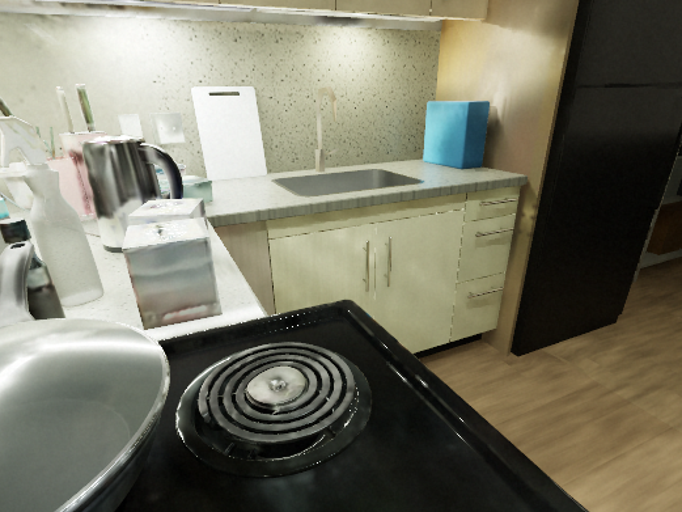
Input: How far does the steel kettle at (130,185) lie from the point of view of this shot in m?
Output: The steel kettle at (130,185) sits about 0.874m away.
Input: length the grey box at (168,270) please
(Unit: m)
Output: That's around 0.166m.
